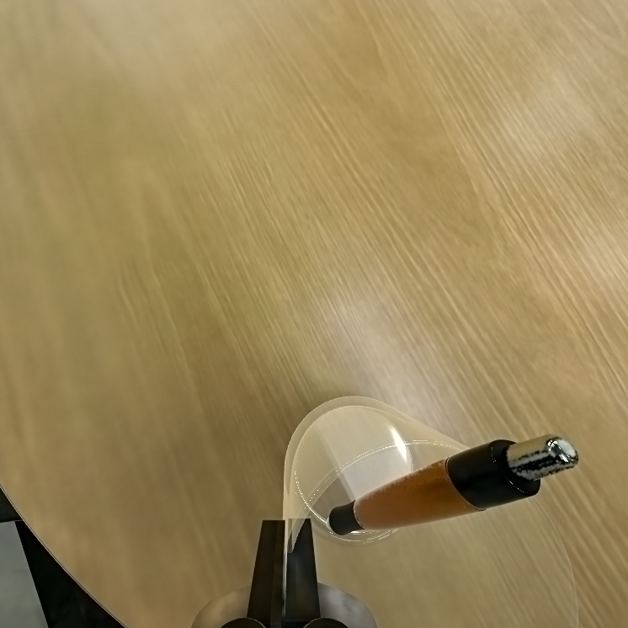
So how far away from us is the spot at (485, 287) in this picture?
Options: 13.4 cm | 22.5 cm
22.5 cm

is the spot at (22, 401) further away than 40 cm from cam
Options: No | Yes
No

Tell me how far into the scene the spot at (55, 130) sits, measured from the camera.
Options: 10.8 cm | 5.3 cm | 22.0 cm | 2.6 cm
22.0 cm

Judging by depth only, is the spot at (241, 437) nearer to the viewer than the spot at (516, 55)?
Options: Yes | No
Yes

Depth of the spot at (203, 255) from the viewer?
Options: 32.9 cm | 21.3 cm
21.3 cm

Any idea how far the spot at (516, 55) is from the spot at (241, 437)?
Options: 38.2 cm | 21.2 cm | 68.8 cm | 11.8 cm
38.2 cm

